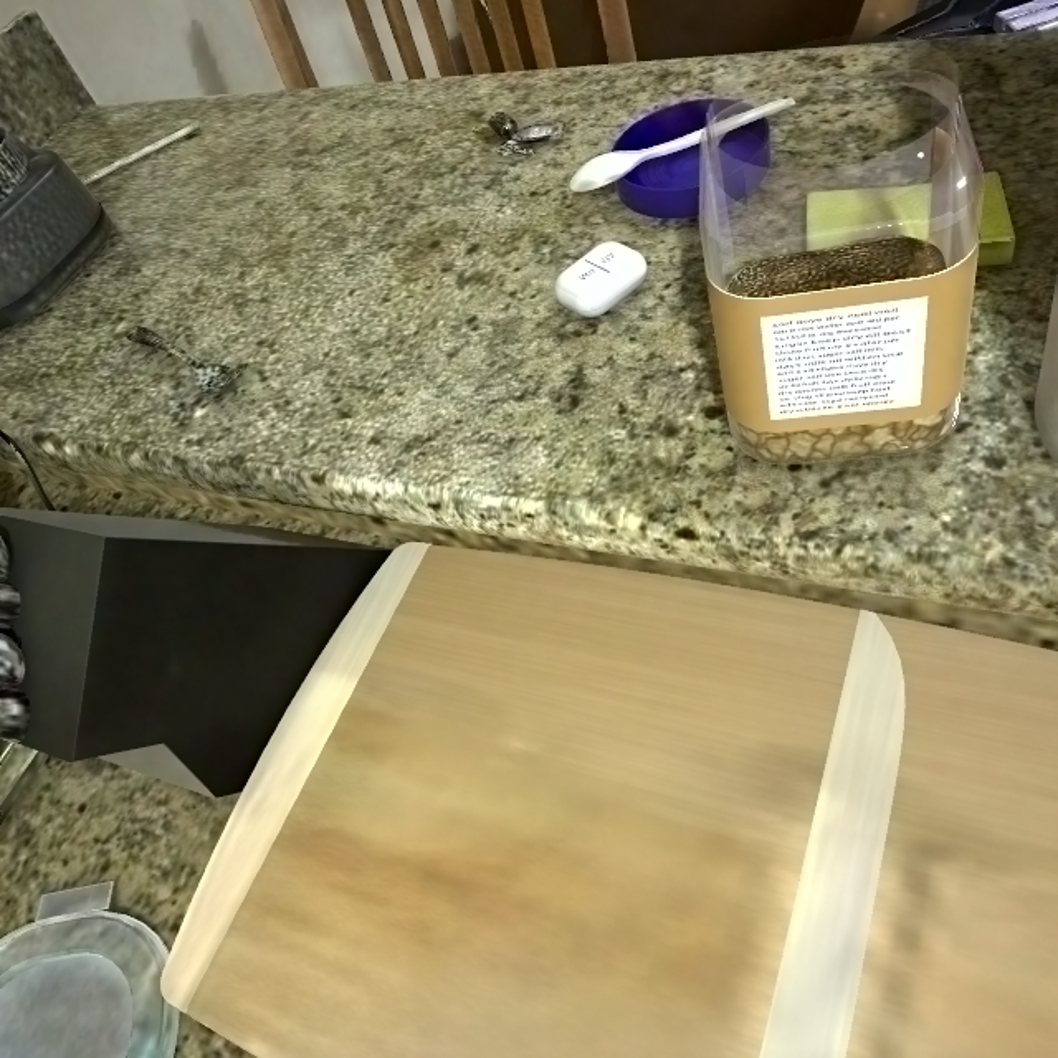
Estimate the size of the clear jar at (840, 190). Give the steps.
True size ≈ 19.9 cm
Edges: (828, 38), (863, 457)
Size in pixels = sqrt((863 - 828)^2 + (457 - 38)^2) = 420 px
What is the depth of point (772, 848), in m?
0.474
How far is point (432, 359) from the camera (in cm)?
64.2
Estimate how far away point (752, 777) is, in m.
0.499
